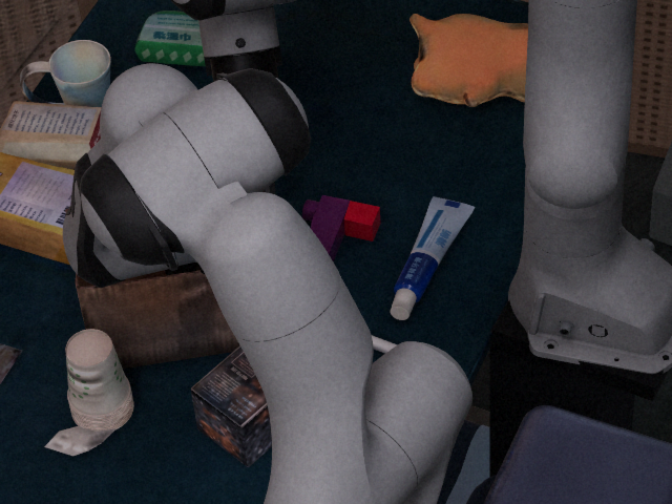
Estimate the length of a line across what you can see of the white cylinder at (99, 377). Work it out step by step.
Real size ≈ 14.3 cm
Edge pixels: (83, 452), (108, 336)
Apparent size = √((108 − 83)² + (452 − 336)²) = 119 px
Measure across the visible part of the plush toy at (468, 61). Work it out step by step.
Real size ≈ 12.2 cm
Edge pixels: (468, 13), (468, 106)
Apparent size = 106 − 13 = 93 px
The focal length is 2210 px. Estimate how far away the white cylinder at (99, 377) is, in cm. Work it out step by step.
Depth = focal length × real size ÷ apparent size = 2210 × 14.3 ÷ 119 = 265.6 cm
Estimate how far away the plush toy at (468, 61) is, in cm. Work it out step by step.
Depth = focal length × real size ÷ apparent size = 2210 × 12.2 ÷ 93 = 289.9 cm
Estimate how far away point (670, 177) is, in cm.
360.1
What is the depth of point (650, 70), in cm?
358.6
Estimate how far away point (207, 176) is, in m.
1.946
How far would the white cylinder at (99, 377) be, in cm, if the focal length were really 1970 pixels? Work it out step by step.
Depth = focal length × real size ÷ apparent size = 1970 × 14.3 ÷ 119 = 236.7 cm
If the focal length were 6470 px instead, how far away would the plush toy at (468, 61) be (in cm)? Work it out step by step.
Depth = focal length × real size ÷ apparent size = 6470 × 12.2 ÷ 93 = 848.8 cm
